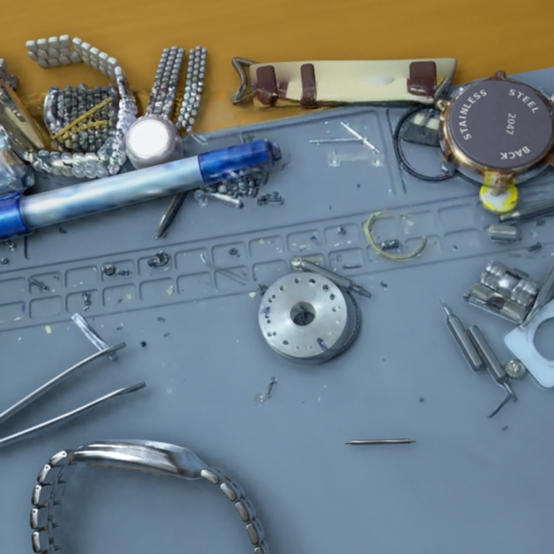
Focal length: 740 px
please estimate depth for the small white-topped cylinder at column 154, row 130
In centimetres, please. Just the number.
29.5

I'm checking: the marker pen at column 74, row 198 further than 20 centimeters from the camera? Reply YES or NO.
YES

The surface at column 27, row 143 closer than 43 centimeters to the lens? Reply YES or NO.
YES

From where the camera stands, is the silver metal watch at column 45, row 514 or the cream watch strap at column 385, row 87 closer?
silver metal watch

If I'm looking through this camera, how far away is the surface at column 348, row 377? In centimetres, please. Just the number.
27.1

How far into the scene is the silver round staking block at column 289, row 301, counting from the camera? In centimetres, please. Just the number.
26.9

